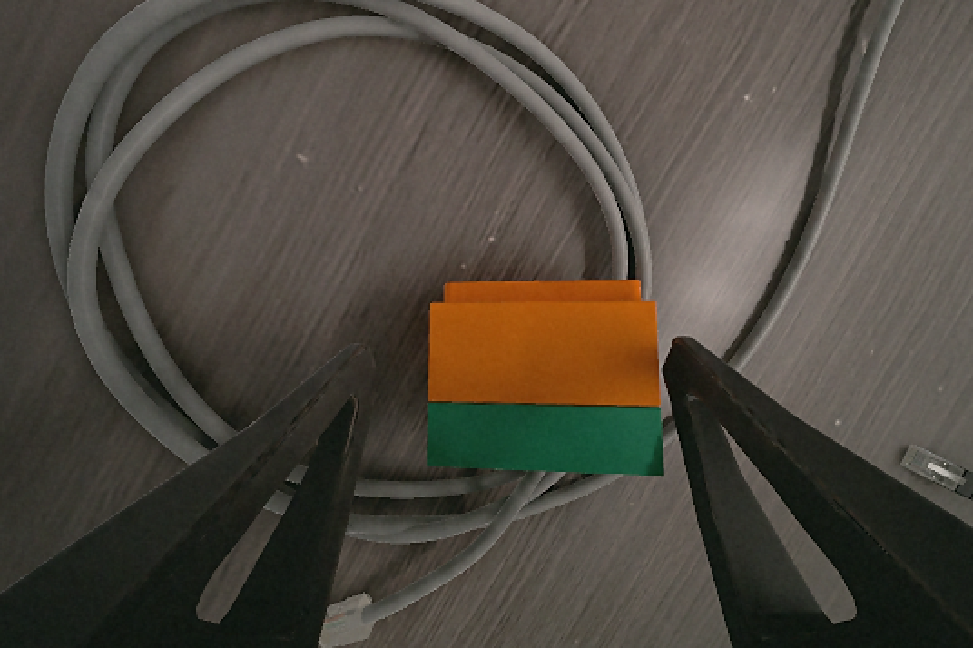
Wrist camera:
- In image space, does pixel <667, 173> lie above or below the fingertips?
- Above.
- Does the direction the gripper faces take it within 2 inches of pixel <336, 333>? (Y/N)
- N.
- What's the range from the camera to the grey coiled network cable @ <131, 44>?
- 4.1 inches.
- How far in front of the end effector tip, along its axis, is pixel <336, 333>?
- 0.9 inches.
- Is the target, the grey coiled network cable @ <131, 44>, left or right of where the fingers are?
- Left.
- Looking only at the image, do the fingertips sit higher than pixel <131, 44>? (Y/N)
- N.
